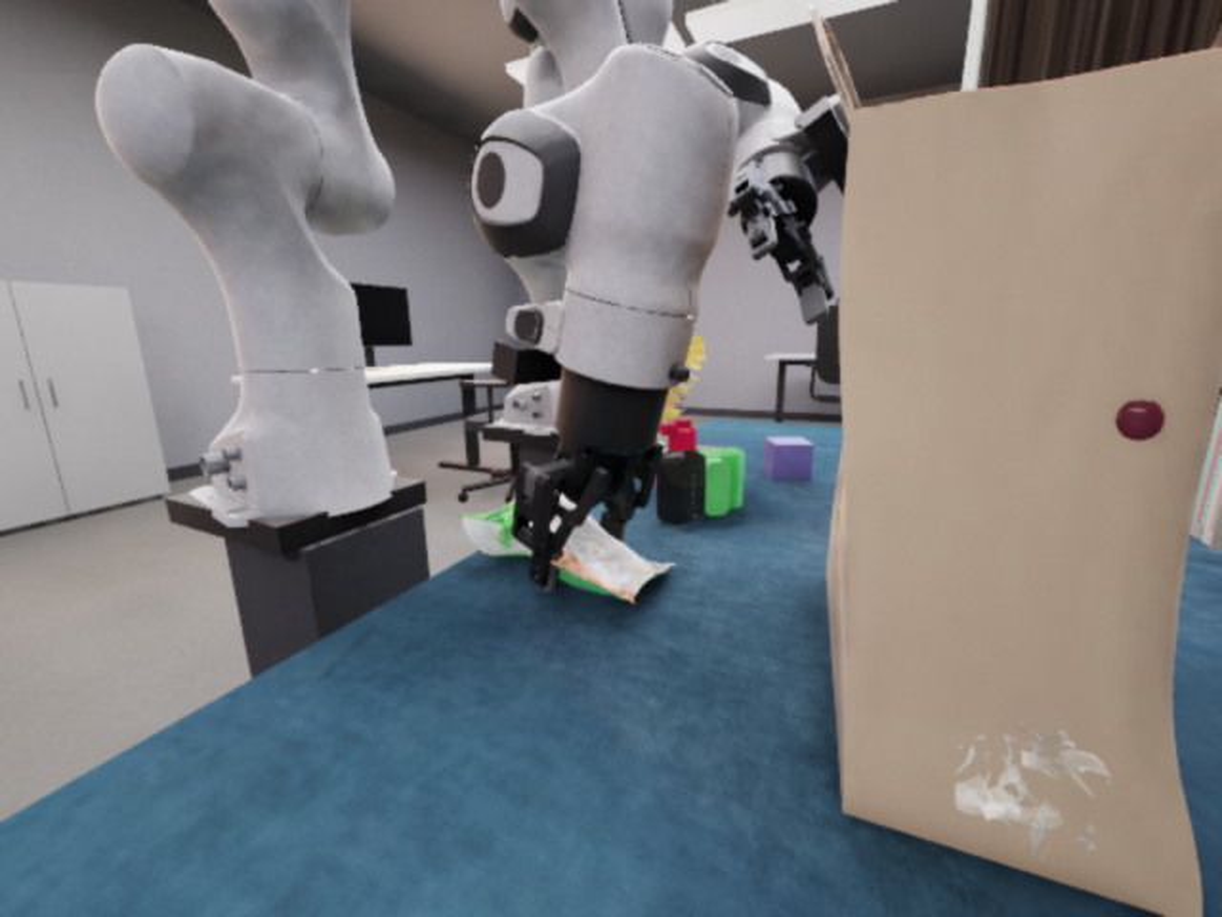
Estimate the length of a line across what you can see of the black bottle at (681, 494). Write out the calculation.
Real span ≈ 7.5 cm
Edges: (681, 450), (681, 525)
Span in pixels = 525 − 450 = 75 px
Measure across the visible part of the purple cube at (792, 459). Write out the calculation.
Real span ≈ 6.2 cm
Edges: (763, 459), (812, 459)
Span in pixels = 812 − 763 = 49 px
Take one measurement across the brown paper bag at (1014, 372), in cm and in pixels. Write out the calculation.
Real span ≈ 26.2 cm
Edges: (1014, 86), (1014, 867)
Span in pixels = 867 − 86 = 781 px
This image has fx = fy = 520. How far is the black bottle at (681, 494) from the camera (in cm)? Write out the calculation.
Distance = focal length × real span ÷ span in pixels = 520 × 7.5 ÷ 75 = 52.0 cm
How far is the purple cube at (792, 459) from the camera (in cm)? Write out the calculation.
Distance = focal length × real span ÷ span in pixels = 520 × 6.2 ÷ 49 = 65.8 cm
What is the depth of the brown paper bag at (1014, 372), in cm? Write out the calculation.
Distance = focal length × real span ÷ span in pixels = 520 × 26.2 ÷ 781 = 17.4 cm
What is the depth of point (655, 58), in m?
0.260
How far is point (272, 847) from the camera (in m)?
0.196
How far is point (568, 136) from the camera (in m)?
0.294
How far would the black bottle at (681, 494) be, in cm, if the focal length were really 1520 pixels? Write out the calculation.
Distance = focal length × real span ÷ span in pixels = 1520 × 7.5 ÷ 75 = 152.0 cm
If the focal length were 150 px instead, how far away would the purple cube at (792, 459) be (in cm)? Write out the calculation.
Distance = focal length × real span ÷ span in pixels = 150 × 6.2 ÷ 49 = 19.0 cm
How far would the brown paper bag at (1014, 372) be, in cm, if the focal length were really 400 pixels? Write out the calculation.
Distance = focal length × real span ÷ span in pixels = 400 × 26.2 ÷ 781 = 13.4 cm
